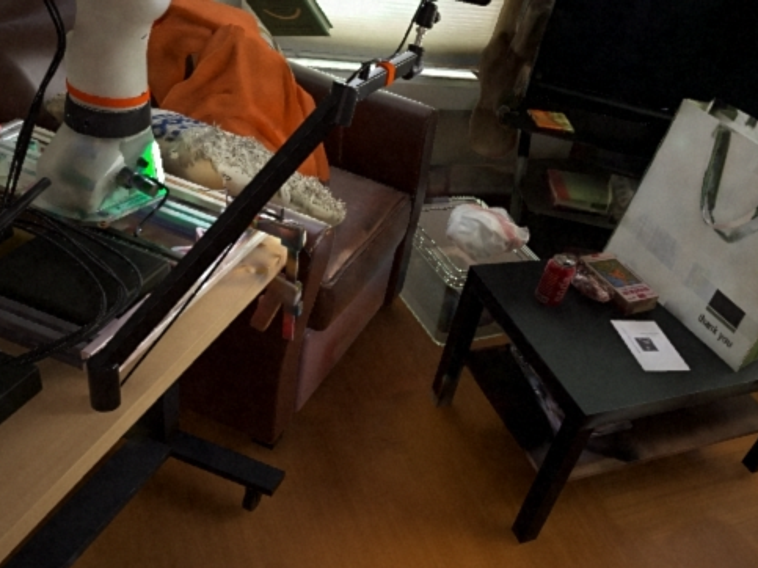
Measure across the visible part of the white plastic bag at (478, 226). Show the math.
Actual span ≈ 21.5 cm
Edge pixels: (455, 208), (509, 252)
Span in pixels = √((509 - 455)² + (252 - 208)²) = 70 px
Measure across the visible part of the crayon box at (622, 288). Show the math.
Actual span ≈ 21.9 cm
Edge pixels: (585, 255), (647, 310)
Span in pixels = √((647 - 585)² + (310 - 255)²) = 83 px
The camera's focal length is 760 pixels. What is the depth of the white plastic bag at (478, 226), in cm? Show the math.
Depth = focal length × actual span / span in pixels = 760 × 21.5 / 70 = 233.4 cm
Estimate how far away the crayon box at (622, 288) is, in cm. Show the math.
Depth = focal length × actual span / span in pixels = 760 × 21.9 / 83 = 200.5 cm
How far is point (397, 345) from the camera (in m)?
2.373
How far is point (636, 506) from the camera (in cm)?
209.5
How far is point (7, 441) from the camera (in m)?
0.888
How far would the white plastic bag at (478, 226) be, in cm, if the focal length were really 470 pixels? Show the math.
Depth = focal length × actual span / span in pixels = 470 × 21.5 / 70 = 144.4 cm
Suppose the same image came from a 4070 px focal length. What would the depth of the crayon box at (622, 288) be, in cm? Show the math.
Depth = focal length × actual span / span in pixels = 4070 × 21.9 / 83 = 1073.9 cm
